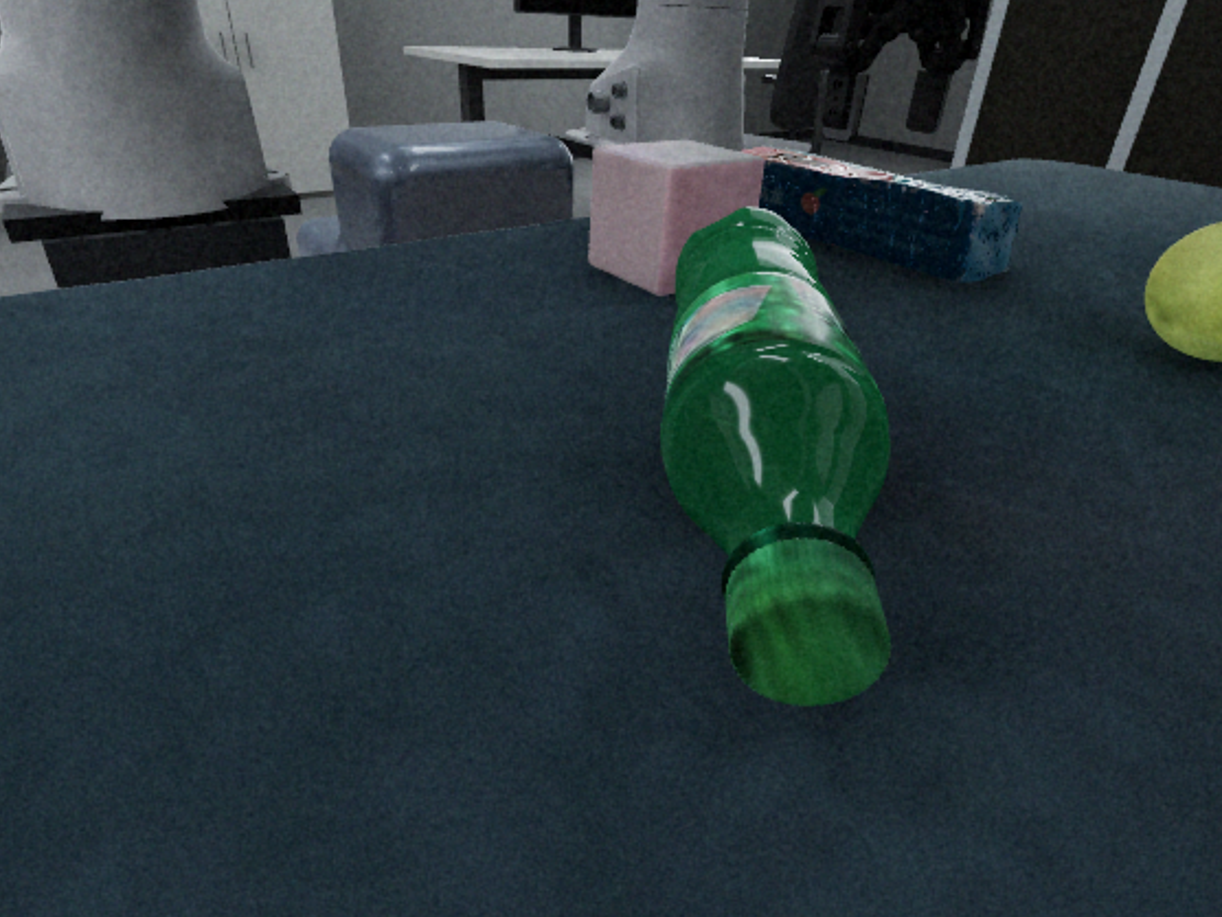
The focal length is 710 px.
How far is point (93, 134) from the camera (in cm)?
44.1
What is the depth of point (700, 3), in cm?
66.2
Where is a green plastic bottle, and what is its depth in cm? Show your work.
Pixel: (731, 409)
Opposite edges: (662, 413), (877, 384)
Apparent size = √((877 - 662)² + (413 - 384)²) = 217 px
Real size ≈ 5.8 cm
Distance = focal length × real size / apparent size = 710 × 5.8 / 217 = 19.0 cm
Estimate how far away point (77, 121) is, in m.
0.437
